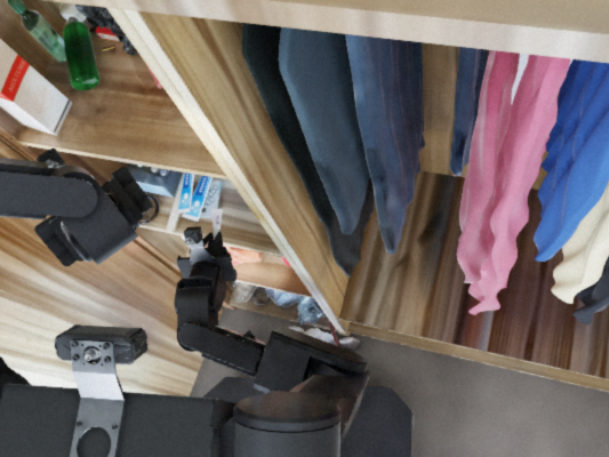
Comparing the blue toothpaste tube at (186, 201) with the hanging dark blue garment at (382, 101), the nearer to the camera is the hanging dark blue garment.
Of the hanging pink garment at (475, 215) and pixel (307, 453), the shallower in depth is pixel (307, 453).
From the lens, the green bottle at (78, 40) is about 103 cm away.
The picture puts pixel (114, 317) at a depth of 147 cm.
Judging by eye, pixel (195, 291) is 112 cm from the camera.
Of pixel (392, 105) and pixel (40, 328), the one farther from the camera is pixel (40, 328).
